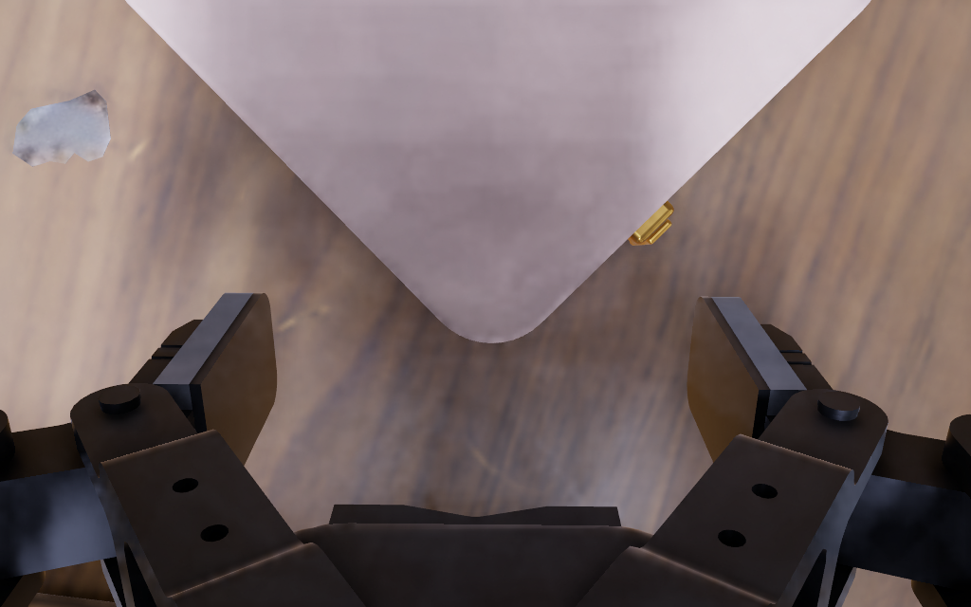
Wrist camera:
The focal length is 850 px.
**Question:** Tell me how far into the scene the spot at column 917, row 328 sits, measured from the camera. (in m)
**Answer:** 0.195 meters

**Question:** Which do the jaws come closer to, the spot at column 113, row 601 or the spot at column 516, row 405?
**Answer:** The spot at column 516, row 405

